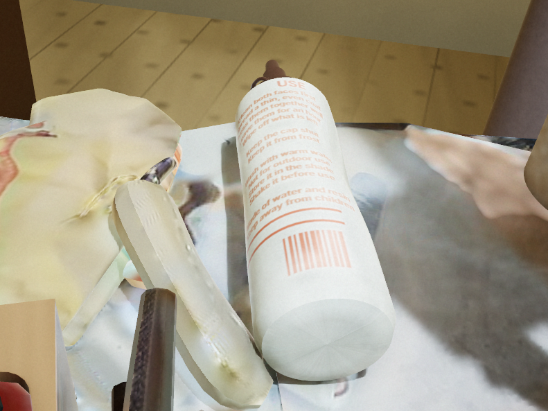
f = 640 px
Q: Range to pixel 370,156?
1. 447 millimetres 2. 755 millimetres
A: 1
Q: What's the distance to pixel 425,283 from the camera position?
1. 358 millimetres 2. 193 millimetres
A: 1
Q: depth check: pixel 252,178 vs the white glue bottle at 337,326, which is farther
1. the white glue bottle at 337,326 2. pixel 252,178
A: 2
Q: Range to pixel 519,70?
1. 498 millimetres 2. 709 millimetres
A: 2
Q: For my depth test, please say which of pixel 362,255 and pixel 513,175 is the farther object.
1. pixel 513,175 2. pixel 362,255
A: 1
